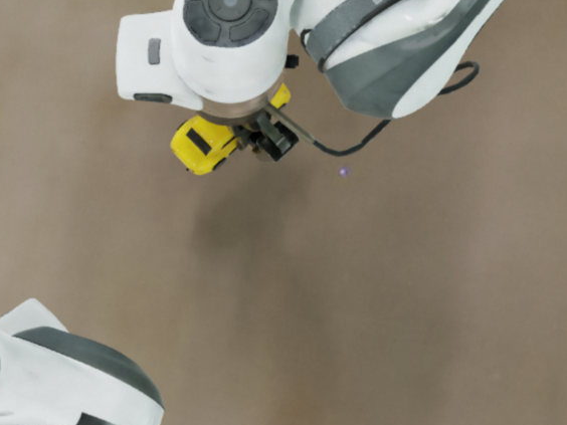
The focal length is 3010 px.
**Question:** distance camera the point at (x=75, y=246)
Answer in a sentence.
**Answer:** The camera is 2.58 metres from the point at (x=75, y=246).

**Question:** distance camera the point at (x=397, y=327)
Answer in a sentence.
**Answer:** The camera is 2.57 metres from the point at (x=397, y=327).

**Question:** distance camera the point at (x=112, y=12)
Answer in a sentence.
**Answer:** The camera is 2.63 metres from the point at (x=112, y=12).

**Question:** distance camera the point at (x=278, y=399)
Answer in a sentence.
**Answer:** The camera is 2.55 metres from the point at (x=278, y=399).

**Question:** distance camera the point at (x=537, y=417)
Answer in a sentence.
**Answer:** The camera is 2.55 metres from the point at (x=537, y=417).

**Question:** distance camera the point at (x=400, y=133)
Answer in a sentence.
**Answer:** The camera is 2.61 metres from the point at (x=400, y=133).

**Question:** Tell me how far it is between the point at (x=75, y=246) and the point at (x=278, y=399). Tell me briefly.
**Answer:** Looks like 0.22 metres.

**Question:** So how far is the point at (x=362, y=200) from the point at (x=112, y=12)? Tell me briefly.
**Answer:** Estimated: 0.28 metres.

